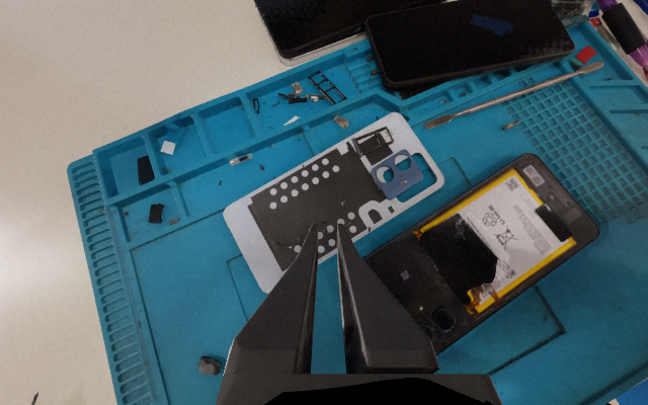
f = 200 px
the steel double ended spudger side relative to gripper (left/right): right
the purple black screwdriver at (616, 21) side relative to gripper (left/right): right
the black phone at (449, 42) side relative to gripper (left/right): right
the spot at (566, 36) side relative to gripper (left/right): right
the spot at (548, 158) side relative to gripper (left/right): right
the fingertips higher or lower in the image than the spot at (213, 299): higher
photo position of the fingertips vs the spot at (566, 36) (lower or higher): lower
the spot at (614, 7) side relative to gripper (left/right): right
